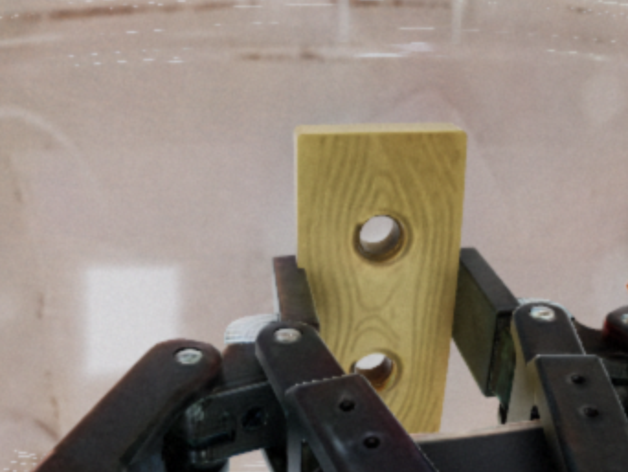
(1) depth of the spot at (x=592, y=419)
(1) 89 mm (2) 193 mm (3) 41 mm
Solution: (1)
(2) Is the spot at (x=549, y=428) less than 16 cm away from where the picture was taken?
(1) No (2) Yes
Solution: (2)
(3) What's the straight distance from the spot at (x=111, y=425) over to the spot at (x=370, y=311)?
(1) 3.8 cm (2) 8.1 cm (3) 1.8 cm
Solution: (2)
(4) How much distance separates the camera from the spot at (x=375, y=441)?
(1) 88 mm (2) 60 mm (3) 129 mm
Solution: (1)
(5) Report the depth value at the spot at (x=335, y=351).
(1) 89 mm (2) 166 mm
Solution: (2)
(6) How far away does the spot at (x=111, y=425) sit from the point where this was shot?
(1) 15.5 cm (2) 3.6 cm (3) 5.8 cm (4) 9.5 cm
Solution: (4)
